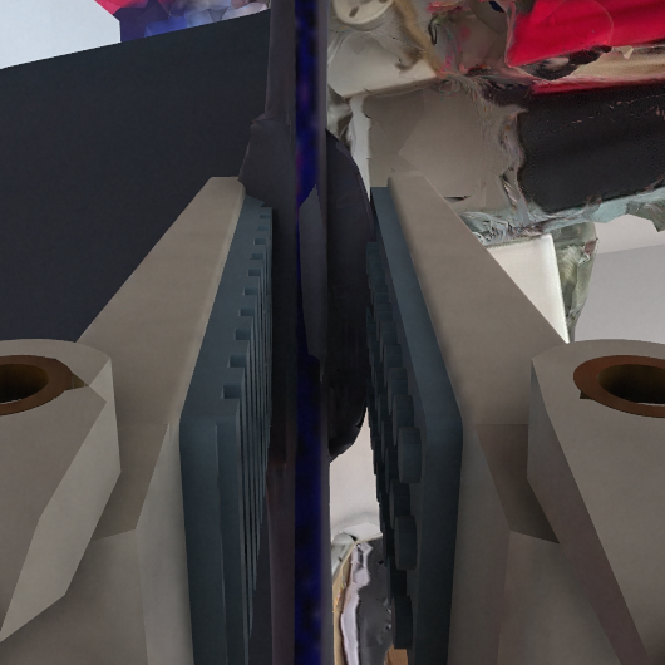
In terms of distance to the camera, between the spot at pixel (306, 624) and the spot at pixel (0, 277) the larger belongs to the spot at pixel (0, 277).
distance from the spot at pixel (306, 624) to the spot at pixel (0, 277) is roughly twenty-two centimetres
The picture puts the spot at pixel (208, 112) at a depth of twenty-seven centimetres.
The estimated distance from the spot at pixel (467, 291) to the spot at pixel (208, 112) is twenty-two centimetres.
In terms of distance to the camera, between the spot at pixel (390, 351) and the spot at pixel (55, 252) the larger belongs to the spot at pixel (55, 252).
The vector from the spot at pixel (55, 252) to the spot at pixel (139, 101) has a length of six centimetres.
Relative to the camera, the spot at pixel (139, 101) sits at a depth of twenty-eight centimetres.
